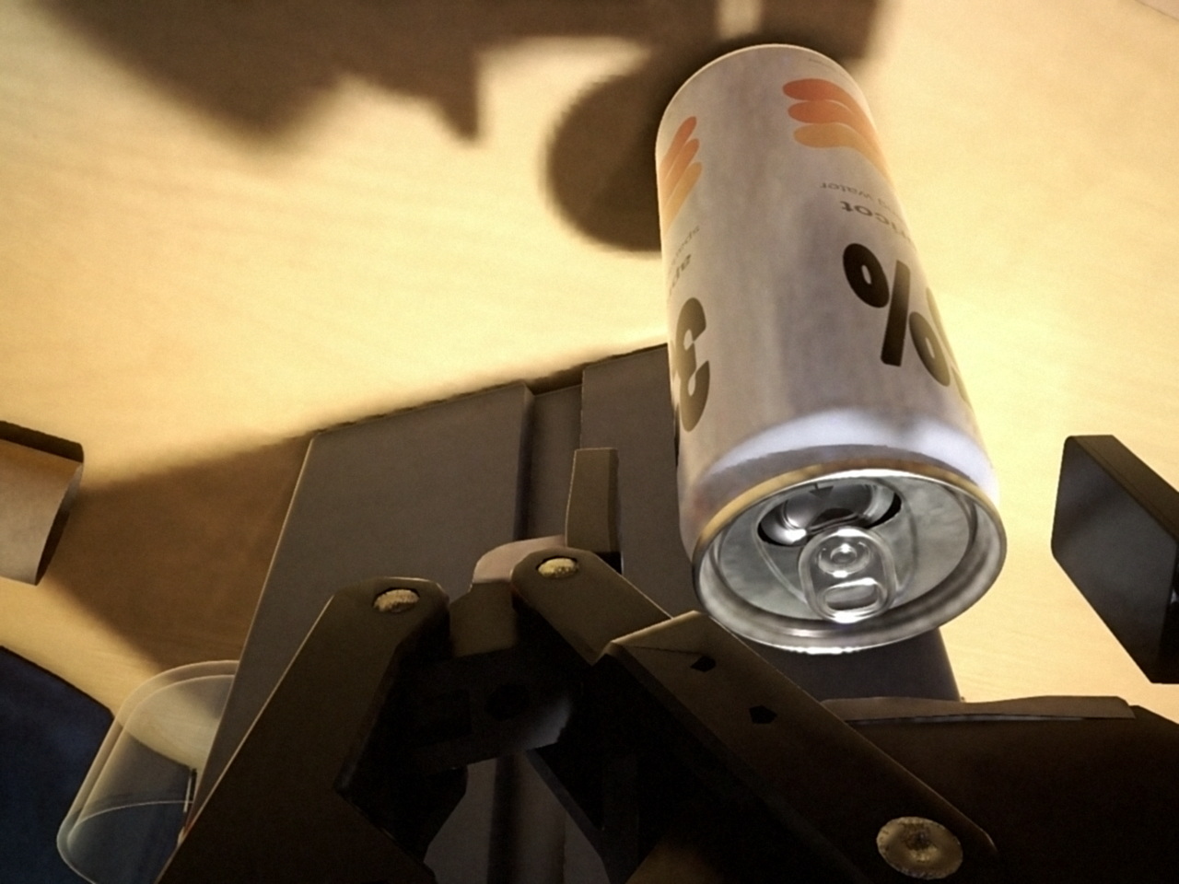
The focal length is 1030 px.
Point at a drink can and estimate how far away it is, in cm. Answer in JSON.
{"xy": [802, 502], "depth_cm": 17.9}
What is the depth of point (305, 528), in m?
0.330
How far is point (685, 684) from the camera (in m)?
0.092
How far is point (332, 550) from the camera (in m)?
0.319
